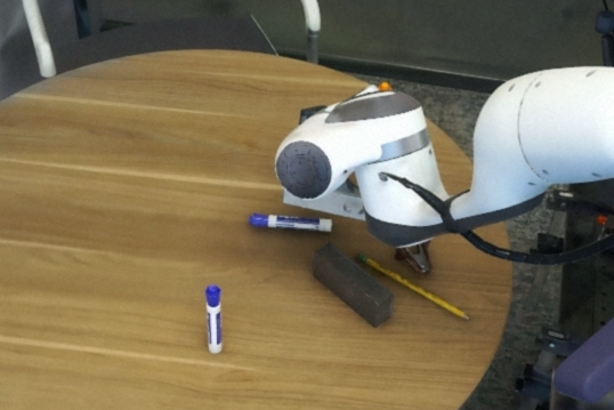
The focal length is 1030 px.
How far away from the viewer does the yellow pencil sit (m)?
1.4
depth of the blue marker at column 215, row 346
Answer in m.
1.3
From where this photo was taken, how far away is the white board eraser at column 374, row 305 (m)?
1.4
